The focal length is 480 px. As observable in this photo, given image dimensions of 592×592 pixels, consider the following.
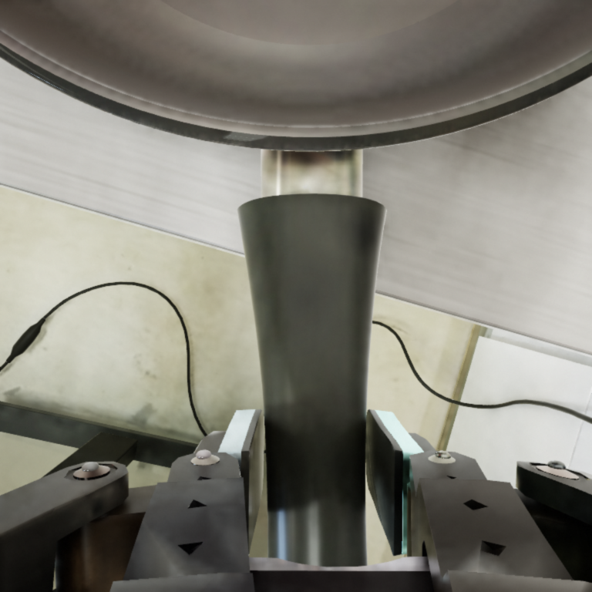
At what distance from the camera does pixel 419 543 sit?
0.066 metres

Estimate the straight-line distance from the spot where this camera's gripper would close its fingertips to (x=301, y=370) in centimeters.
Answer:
2.8

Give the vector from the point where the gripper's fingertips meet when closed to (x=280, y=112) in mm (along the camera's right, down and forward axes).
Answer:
(-11, -105, 37)

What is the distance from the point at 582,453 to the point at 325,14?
0.622 metres

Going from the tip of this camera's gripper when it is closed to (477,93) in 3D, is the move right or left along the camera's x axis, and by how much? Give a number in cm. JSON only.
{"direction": "right", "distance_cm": 5.3}

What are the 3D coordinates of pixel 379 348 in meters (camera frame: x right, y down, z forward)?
(0.193, 0.122, 1.118)

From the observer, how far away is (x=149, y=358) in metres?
1.109

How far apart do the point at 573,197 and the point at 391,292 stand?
0.081 m

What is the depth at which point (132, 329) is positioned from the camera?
1106 mm

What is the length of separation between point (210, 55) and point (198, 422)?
3.315ft

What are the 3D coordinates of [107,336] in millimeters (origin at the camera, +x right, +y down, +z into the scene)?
(-430, 92, 1106)

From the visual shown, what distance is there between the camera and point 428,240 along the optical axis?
191 mm

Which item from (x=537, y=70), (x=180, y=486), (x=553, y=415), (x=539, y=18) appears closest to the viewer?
(x=180, y=486)

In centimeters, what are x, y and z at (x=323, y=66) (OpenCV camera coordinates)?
(1.0, -8.7, 18.4)

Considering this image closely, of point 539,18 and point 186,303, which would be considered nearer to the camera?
point 539,18

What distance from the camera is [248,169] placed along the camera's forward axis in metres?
0.189

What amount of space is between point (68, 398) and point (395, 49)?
3.700ft

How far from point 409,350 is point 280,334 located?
3.410 feet

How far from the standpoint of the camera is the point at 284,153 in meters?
0.141

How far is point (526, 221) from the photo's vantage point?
0.191 m

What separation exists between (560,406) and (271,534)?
0.643 metres

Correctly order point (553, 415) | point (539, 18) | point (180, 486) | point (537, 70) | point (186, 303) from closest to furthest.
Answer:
point (180, 486) < point (537, 70) < point (539, 18) < point (553, 415) < point (186, 303)

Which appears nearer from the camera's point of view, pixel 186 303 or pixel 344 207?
pixel 344 207

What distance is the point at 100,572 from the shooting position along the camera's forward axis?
0.077 m

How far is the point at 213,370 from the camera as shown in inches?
43.80

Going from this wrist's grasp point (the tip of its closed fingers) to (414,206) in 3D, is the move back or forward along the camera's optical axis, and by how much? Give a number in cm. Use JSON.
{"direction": "forward", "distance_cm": 5.7}

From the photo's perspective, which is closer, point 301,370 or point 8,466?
point 301,370
